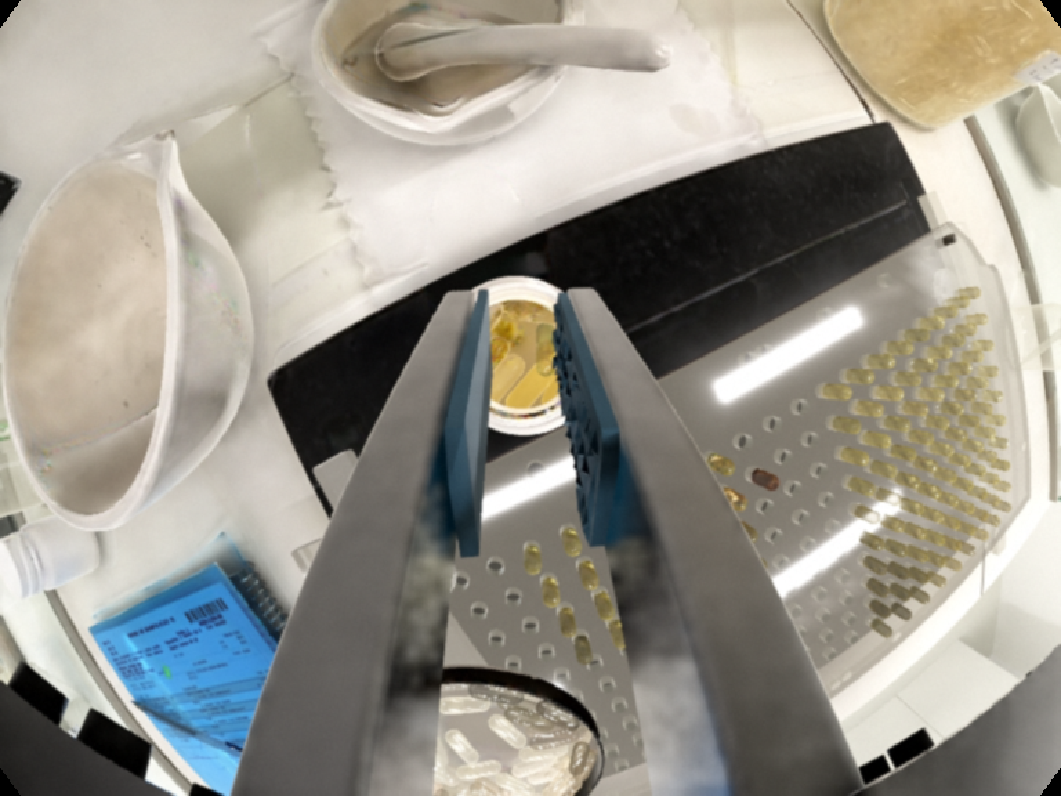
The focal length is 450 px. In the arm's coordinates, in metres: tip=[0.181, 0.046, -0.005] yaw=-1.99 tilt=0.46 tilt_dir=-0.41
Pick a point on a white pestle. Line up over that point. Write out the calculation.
White pestle: pixel (399, 51)
Where the gripper would land: (520, 345)
Gap right in the picture ≈ -0.055 m
Gap up in the picture ≈ 0.147 m
Picture right, in the arm's axes = (cos(yaw), sin(yaw)) = (cos(-1.99), sin(-1.99)) = (-0.407, -0.913)
Picture up, in the arm's axes = (-sin(yaw), cos(yaw)) = (0.913, -0.407)
Move = gap right · picture right + gap up · picture up = -0.055 · (-0.407, -0.913) + 0.147 · (0.913, -0.407) = (0.157, -0.010) m
New position = tip + move = (0.181, 0.046) + (0.157, -0.010) = (0.338, 0.036) m
Length of the move = √(0.157² + (-0.010)²) = 0.157 m
Lined up before moving (within 0.02 m)? 0.157 ≥ 0.02, so no
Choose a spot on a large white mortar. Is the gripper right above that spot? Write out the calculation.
Large white mortar: pixel (118, 306)
Where the gripper would land: (520, 345)
Gap right in the picture ≈ -0.238 m
Gap up in the picture ≈ 0.041 m
Picture right, in the arm's axes = (cos(yaw), sin(yaw)) = (cos(-1.99), sin(-1.99)) = (-0.407, -0.913)
Picture up, in the arm's axes = (-sin(yaw), cos(yaw)) = (0.913, -0.407)
Move = gap right · picture right + gap up · picture up = -0.238 · (-0.407, -0.913) + 0.041 · (0.913, -0.407) = (0.134, 0.201) m
New position = tip + move = (0.181, 0.046) + (0.134, 0.201) = (0.315, 0.247) m
Length of the move = √(0.134² + 0.201²) = 0.242 m
Lined up (within 0.02 m)? 0.242 ≥ 0.02, so no
